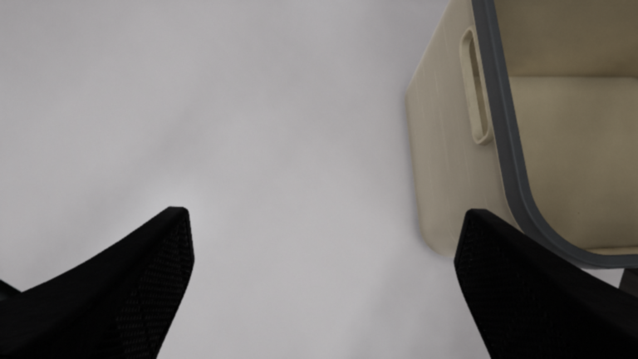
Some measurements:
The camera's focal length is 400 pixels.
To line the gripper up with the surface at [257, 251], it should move 6.5 cm left and 18.3 cm down.
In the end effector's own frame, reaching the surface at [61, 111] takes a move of 27.3 cm left, 6.2 cm down and 30.8 cm forward.
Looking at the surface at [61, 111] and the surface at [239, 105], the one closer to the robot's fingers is the surface at [239, 105].
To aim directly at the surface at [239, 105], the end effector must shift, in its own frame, down.
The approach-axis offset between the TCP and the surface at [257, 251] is 22.8 cm.
